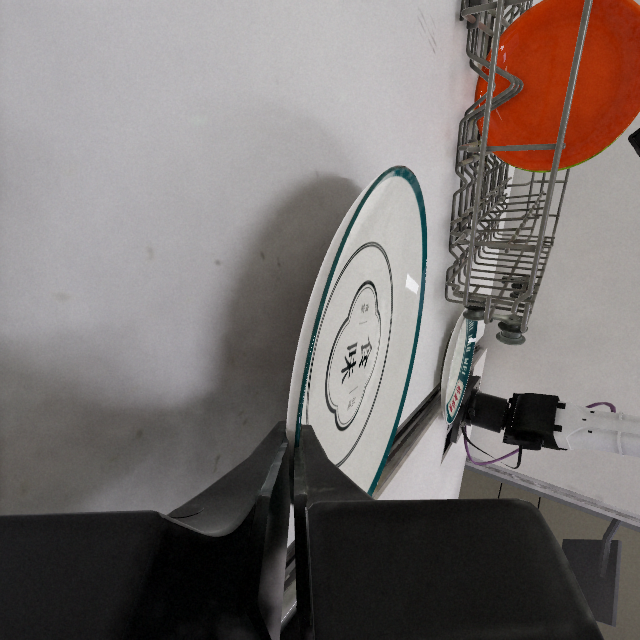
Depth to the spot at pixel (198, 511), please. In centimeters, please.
Approx. 6.9 centimeters.
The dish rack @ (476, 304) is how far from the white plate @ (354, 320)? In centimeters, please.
Approx. 29.8 centimeters.
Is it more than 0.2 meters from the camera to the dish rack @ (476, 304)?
Yes.
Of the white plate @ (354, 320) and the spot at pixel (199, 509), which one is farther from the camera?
The white plate @ (354, 320).
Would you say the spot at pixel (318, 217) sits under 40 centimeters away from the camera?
Yes.
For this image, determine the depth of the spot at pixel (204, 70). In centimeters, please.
Approx. 11.8 centimeters.
